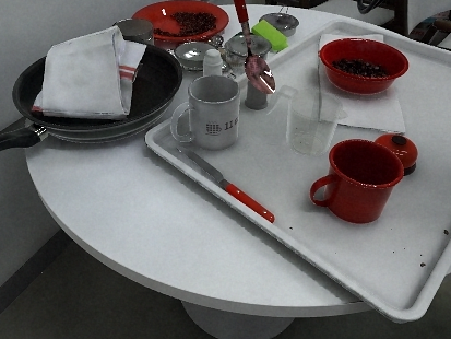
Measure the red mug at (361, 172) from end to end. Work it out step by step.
Real span ≈ 11.4 cm
Opposite edges: (336, 216), (378, 143)
Span in pixels = √((378 − 336)² + (216 − 143)²) = 84 px
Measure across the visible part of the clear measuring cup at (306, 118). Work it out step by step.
Real span ≈ 11.6 cm
Opposite edges: (270, 96), (333, 135)
Span in pixels = √((333 − 270)² + (135 − 96)²) = 74 px
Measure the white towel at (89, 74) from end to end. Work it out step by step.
Real span ≈ 17.8 cm
Opposite edges: (79, 118), (101, 30)
Span in pixels = √((101 − 79)² + (118 − 30)²) = 91 px
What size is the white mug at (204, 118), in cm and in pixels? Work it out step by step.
Real span ≈ 12.1 cm
Opposite edges: (202, 148), (207, 75)
Span in pixels = √((207 − 202)² + (148 − 75)²) = 73 px
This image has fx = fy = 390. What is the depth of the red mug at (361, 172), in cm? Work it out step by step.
Depth = focal length × real span / span in pixels = 390 × 11.4 / 84 = 52.9 cm
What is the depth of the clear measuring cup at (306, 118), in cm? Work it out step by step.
Depth = focal length × real span / span in pixels = 390 × 11.6 / 74 = 61.1 cm
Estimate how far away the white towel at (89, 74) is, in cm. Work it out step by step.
Depth = focal length × real span / span in pixels = 390 × 17.8 / 91 = 76.3 cm
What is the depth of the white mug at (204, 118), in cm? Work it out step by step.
Depth = focal length × real span / span in pixels = 390 × 12.1 / 73 = 64.6 cm
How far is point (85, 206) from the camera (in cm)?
56.8
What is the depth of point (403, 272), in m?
0.470
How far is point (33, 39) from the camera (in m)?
0.966
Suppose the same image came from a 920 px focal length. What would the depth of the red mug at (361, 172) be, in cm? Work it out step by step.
Depth = focal length × real span / span in pixels = 920 × 11.4 / 84 = 124.9 cm
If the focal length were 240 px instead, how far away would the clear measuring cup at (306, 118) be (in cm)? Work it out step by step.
Depth = focal length × real span / span in pixels = 240 × 11.6 / 74 = 37.6 cm
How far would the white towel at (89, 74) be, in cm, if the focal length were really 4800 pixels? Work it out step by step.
Depth = focal length × real span / span in pixels = 4800 × 17.8 / 91 = 938.9 cm
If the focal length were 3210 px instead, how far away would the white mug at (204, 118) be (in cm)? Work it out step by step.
Depth = focal length × real span / span in pixels = 3210 × 12.1 / 73 = 532.1 cm
